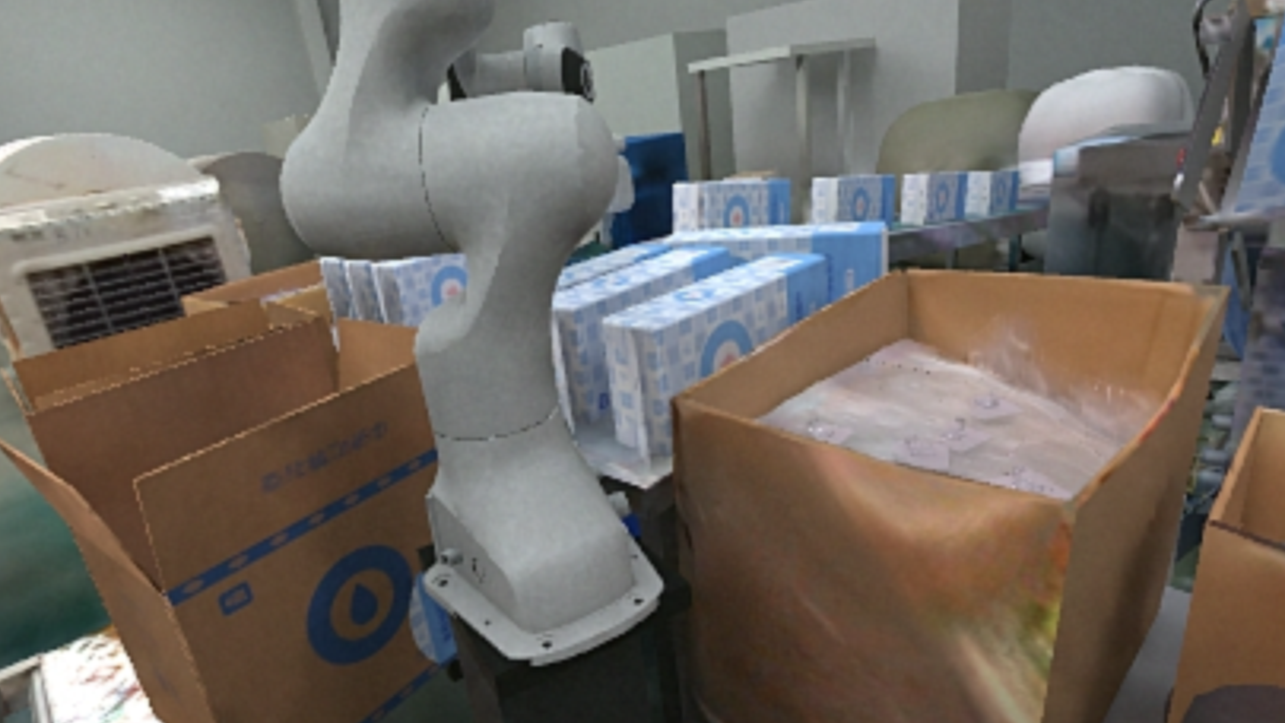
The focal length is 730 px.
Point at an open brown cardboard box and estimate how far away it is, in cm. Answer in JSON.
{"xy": [274, 515], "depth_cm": 78.3}
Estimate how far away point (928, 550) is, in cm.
59.6
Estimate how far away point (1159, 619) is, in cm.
96.5
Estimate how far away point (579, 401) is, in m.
0.953
